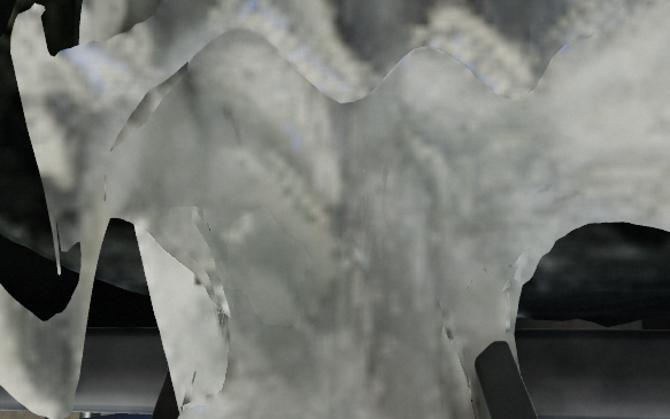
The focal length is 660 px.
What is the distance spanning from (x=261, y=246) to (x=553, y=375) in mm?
82

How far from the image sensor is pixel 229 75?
10.3 cm

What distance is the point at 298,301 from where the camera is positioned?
9.3 cm

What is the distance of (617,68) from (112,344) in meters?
0.127

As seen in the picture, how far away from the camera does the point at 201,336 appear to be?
94 mm

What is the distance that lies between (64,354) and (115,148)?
26 millimetres

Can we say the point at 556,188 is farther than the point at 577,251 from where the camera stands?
No

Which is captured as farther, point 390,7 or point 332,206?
point 332,206

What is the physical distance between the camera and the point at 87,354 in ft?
0.527

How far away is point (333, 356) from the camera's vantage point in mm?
90

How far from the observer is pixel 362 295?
9.4cm

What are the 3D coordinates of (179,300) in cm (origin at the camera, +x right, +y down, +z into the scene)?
(-2.3, 1.4, 9.9)

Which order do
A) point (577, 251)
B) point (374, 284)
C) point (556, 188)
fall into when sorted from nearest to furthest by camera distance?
1. point (374, 284)
2. point (556, 188)
3. point (577, 251)

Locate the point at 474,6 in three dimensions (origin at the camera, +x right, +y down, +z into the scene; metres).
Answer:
(0.016, -0.024, 0.078)

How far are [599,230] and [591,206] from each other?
5.6 centimetres

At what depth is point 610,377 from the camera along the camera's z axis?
14.4 centimetres

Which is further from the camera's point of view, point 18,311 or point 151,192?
point 151,192

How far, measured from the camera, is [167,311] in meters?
0.101

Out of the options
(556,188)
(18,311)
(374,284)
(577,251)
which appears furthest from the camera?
(577,251)

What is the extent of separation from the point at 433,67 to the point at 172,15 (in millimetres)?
42

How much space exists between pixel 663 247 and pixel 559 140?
76 mm

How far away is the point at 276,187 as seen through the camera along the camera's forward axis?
0.102 metres

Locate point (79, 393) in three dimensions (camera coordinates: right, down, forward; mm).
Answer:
(-62, 45, 159)
